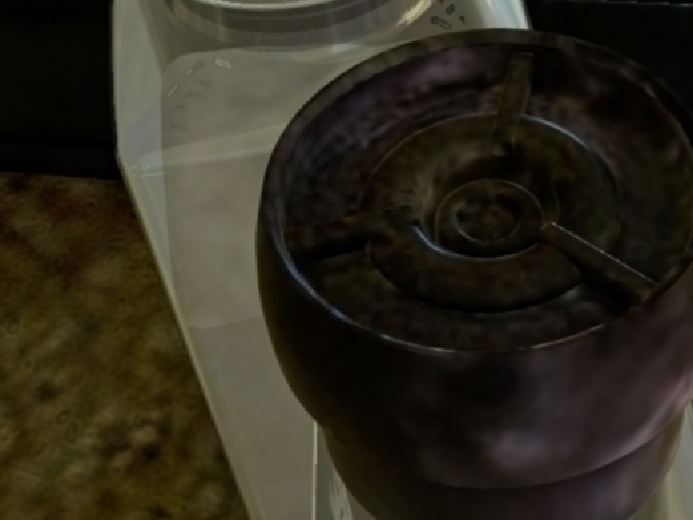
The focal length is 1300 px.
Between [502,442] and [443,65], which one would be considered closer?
[502,442]

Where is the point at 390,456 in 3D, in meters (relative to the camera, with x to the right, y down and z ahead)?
(0.005, 0.021, 0.137)

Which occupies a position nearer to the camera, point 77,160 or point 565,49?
point 565,49

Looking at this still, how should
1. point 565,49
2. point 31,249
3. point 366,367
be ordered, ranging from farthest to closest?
1. point 31,249
2. point 565,49
3. point 366,367

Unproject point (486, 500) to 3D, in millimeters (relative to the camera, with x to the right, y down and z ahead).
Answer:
(15, 27, 144)

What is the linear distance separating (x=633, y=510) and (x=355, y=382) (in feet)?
0.147

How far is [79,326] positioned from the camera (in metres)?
0.357

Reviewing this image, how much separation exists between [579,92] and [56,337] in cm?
23.3

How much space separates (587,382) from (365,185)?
0.119 feet

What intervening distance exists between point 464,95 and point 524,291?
0.032 meters

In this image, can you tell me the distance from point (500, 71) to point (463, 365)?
46 mm

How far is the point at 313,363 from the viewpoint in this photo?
0.441 feet

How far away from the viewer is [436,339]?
0.132 meters

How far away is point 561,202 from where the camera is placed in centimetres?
14.0

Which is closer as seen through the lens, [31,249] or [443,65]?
[443,65]

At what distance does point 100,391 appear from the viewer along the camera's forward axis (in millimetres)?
341

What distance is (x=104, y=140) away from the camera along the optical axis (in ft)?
1.288

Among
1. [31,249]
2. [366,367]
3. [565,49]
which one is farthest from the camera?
[31,249]

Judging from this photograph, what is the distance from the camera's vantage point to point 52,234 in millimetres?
381

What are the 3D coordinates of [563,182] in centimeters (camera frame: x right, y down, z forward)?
(2.4, -0.8, 14.1)

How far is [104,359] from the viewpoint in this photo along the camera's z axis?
348 mm

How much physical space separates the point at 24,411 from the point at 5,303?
0.128ft

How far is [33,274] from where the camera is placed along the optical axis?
372 millimetres
